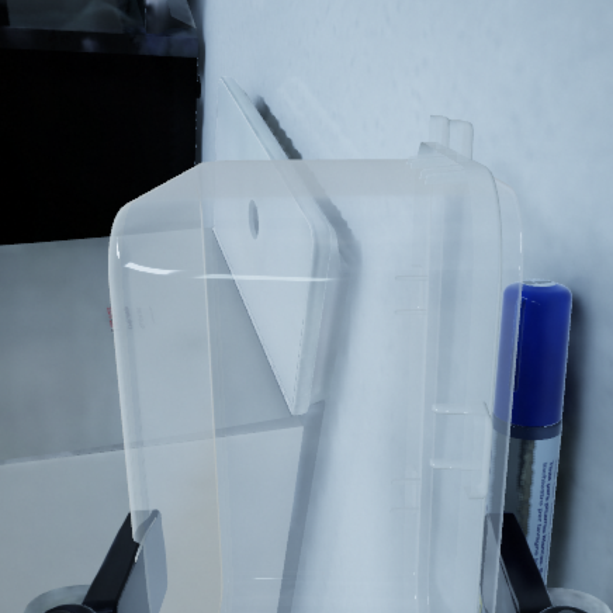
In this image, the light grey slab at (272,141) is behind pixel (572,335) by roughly 18 cm.
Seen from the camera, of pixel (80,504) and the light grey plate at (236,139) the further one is the light grey plate at (236,139).
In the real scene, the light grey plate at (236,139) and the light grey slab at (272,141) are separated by 5 cm, point to point.
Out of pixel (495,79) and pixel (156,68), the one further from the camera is pixel (156,68).
